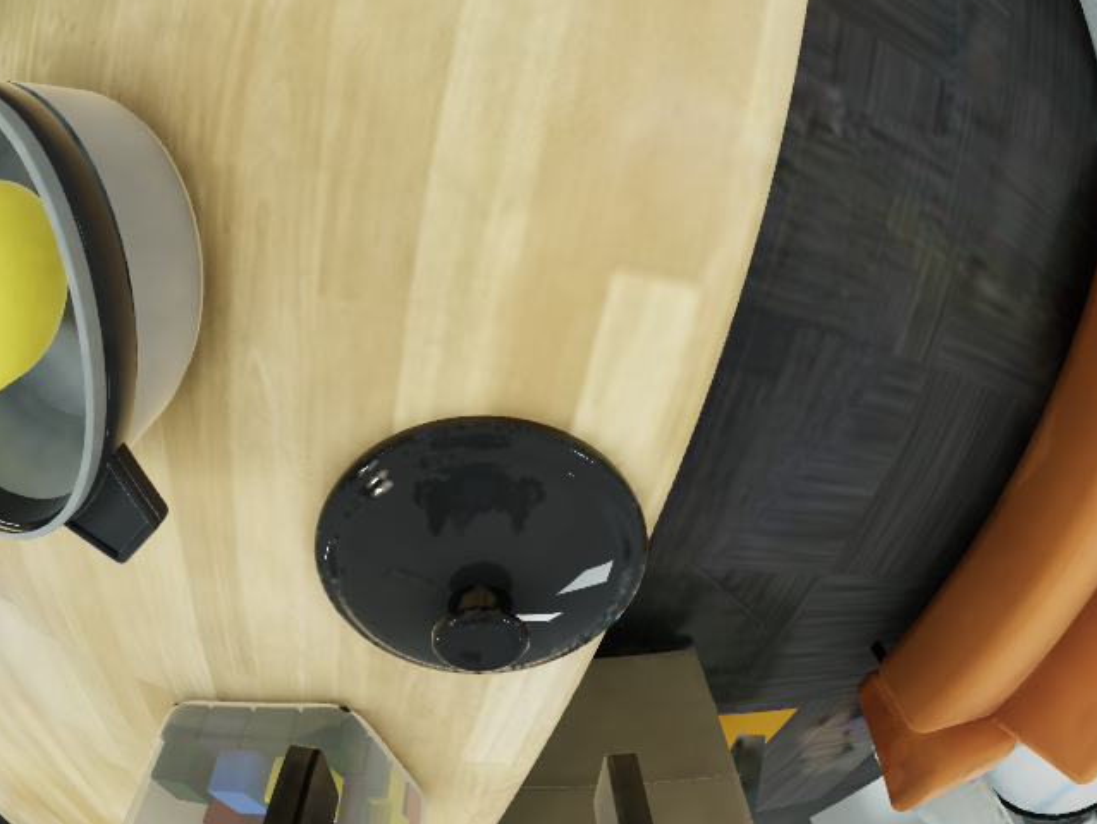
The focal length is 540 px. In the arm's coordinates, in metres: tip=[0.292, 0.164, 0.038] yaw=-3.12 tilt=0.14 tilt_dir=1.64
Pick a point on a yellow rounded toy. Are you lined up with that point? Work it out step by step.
Yellow rounded toy: at (0, 238)
Going straight down, the gripper lands at: (469, 571)
Offset right in the image ≈ -0.119 m
Offset up in the image ≈ 0.115 m
Image right, in the arm's axes = (cos(yaw), sin(yaw)) = (cos(-3.12), sin(-3.12)) = (-1.000, -0.022)
Image up, in the arm's axes = (-sin(yaw), cos(yaw)) = (0.022, -1.000)
Move = offset right * image right + offset up * image up = -0.119 * (-1.000, -0.022) + 0.115 * (0.022, -1.000) = (0.122, -0.112) m
New position = tip + move = (0.292, 0.164) + (0.122, -0.112) = (0.414, 0.052) m
Distance to move = sqrt(0.122^2 + (-0.112)^2) = 0.166 m
Lined up (within 0.02 m)? 0.166 >= 0.02, so no
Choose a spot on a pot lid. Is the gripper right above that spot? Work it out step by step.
Pot lid: at (520, 535)
Going straight down, the gripper lands at: (469, 571)
Offset right in the image ≈ 0.016 m
Offset up in the image ≈ 0.012 m
Image right, in the arm's axes = (cos(yaw), sin(yaw)) = (cos(-3.12), sin(-3.12)) = (-1.000, -0.022)
Image up, in the arm's axes = (-sin(yaw), cos(yaw)) = (0.022, -1.000)
Move = offset right * image right + offset up * image up = 0.016 * (-1.000, -0.022) + 0.012 * (0.022, -1.000) = (-0.016, -0.012) m
New position = tip + move = (0.292, 0.164) + (-0.016, -0.012) = (0.276, 0.152) m
Distance to move = sqrt((-0.016)^2 + (-0.012)^2) = 0.02000 m
Lined up (within 0.02 m)? 0.02000 >= 0.02, so no
